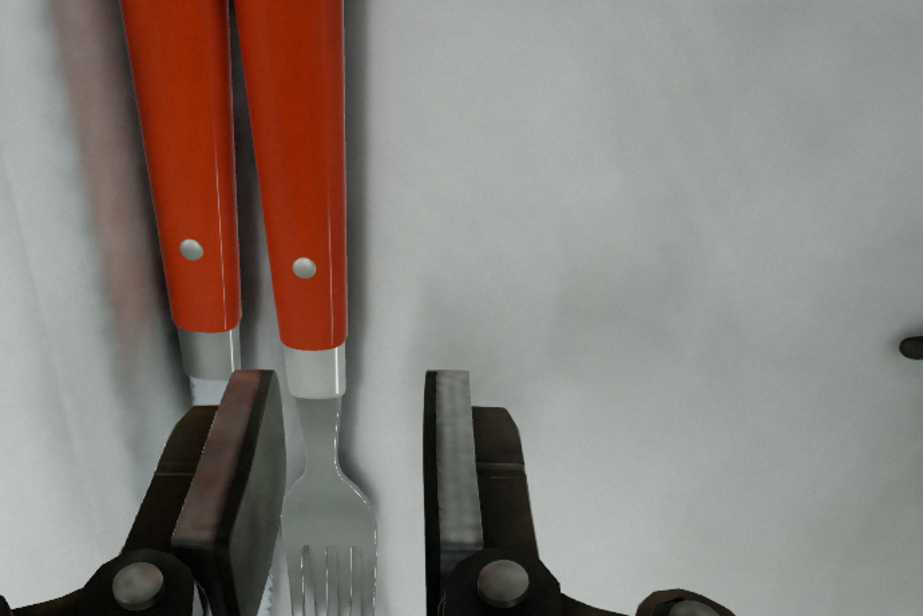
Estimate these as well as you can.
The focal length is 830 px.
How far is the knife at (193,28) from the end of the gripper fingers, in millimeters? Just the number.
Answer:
70
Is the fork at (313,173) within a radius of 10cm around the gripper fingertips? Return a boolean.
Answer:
true
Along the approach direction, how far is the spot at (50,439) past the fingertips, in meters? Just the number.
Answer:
0.063
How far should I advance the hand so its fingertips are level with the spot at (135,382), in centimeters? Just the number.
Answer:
3.6
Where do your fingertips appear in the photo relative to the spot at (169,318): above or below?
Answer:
below
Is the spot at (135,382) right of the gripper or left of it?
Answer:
left
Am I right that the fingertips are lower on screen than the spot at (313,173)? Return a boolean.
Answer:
true
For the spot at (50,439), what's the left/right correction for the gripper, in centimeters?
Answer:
left: 8.3
